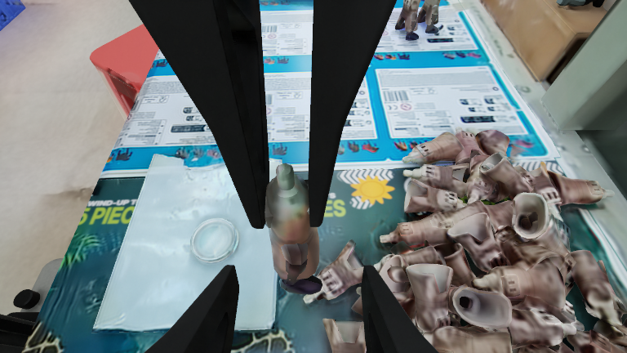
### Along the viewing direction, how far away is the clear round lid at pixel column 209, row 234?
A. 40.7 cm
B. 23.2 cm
B. 23.2 cm

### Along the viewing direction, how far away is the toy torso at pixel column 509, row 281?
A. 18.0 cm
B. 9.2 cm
A. 18.0 cm

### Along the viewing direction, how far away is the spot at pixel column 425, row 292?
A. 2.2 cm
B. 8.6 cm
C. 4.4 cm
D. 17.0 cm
D. 17.0 cm

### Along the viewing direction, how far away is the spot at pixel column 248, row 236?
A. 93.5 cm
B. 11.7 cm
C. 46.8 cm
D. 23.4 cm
D. 23.4 cm

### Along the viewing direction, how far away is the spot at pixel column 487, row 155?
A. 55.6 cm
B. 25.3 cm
B. 25.3 cm

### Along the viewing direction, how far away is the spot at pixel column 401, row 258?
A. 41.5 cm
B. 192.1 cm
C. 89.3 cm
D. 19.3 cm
D. 19.3 cm

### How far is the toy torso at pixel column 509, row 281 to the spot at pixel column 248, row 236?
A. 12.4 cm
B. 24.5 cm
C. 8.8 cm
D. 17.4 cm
D. 17.4 cm

